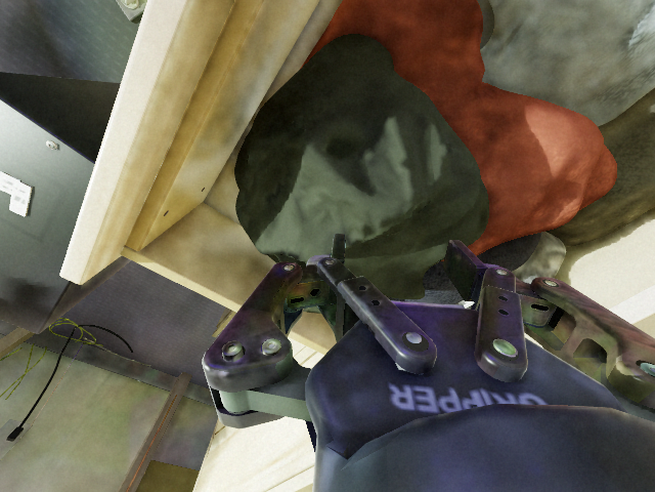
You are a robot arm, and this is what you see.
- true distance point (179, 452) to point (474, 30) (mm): 1904
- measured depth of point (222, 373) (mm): 63
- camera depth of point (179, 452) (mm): 1309
